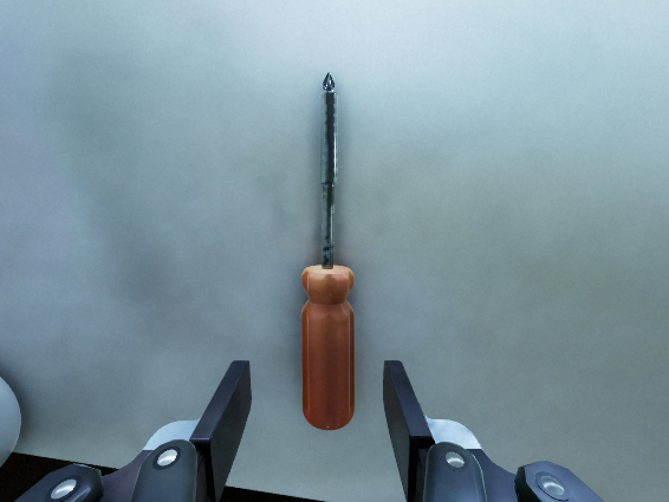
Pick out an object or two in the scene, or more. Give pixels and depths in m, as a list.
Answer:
- orange screwdriver [325, 360]: 0.144 m

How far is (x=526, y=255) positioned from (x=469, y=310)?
4.9cm

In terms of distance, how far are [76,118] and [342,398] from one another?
0.214m

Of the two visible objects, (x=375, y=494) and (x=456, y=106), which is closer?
(x=456, y=106)

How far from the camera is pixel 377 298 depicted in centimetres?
17.3

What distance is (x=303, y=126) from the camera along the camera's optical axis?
0.519ft

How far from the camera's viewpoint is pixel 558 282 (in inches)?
7.06

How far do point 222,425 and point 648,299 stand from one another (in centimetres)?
25.8

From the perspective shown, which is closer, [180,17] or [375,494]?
[180,17]

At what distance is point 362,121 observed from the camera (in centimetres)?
16.0

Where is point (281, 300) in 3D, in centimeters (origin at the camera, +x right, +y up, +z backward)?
(-3.3, -3.0, -16.9)

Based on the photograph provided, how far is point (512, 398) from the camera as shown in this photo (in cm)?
18.6

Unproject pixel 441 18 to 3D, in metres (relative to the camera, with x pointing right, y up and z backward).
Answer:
(0.061, 0.133, -0.157)

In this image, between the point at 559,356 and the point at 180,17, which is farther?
the point at 559,356

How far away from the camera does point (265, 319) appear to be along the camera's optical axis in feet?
0.555

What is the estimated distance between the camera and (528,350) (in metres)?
0.183

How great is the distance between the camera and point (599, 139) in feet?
0.561

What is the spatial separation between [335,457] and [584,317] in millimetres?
186
